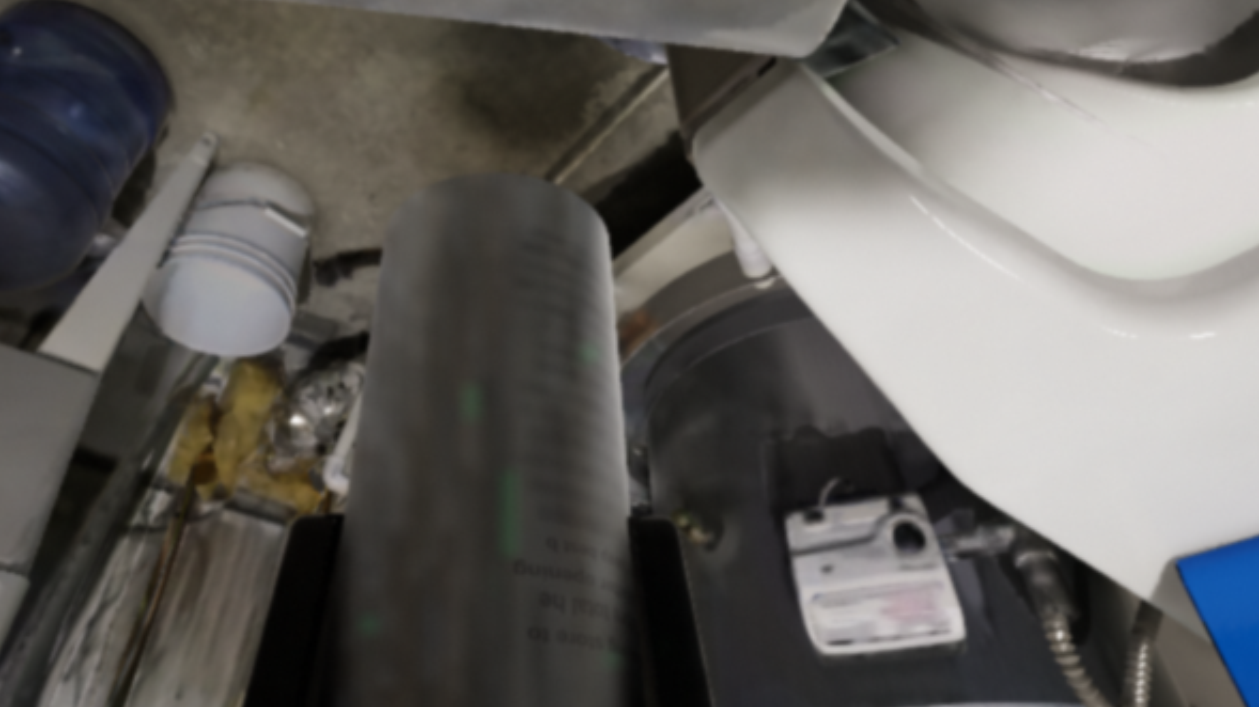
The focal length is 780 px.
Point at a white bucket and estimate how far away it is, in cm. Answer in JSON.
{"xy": [216, 287], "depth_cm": 142.3}
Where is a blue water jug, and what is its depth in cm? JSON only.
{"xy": [22, 216], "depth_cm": 94.2}
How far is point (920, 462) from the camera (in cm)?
75.8
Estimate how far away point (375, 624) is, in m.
0.090
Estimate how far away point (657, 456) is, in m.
0.991
